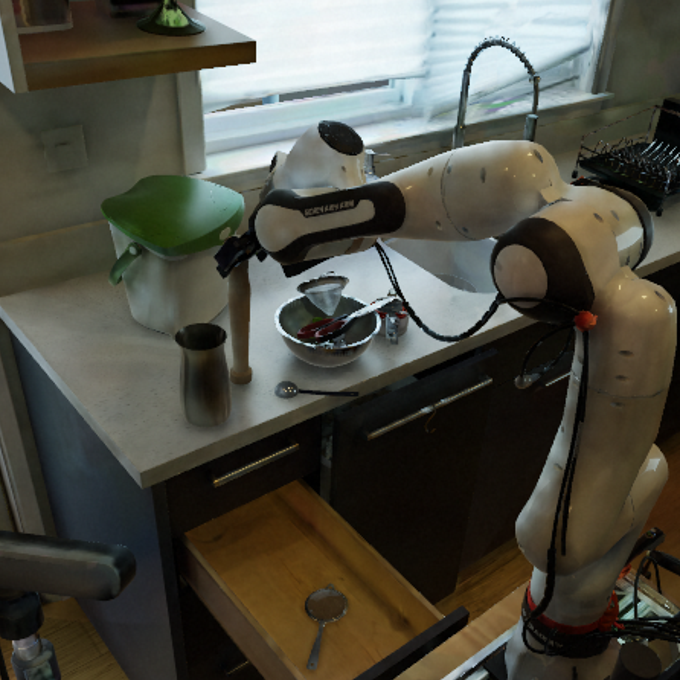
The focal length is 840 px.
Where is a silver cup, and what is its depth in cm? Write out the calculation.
Location: (212, 391)
Endpoints: (200, 323), (207, 426)
Size in pixels = √((207 − 200)² + (426 − 323)²) = 103 px
True size ≈ 17.2 cm
Distance from the camera = focal length × true size / size in pixels = 840 × 17.2 / 103 = 140.3 cm
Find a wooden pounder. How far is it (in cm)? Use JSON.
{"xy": [237, 290], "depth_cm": 139.9}
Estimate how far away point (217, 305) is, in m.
1.663
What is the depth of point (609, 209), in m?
0.902
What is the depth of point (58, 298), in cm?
168.5
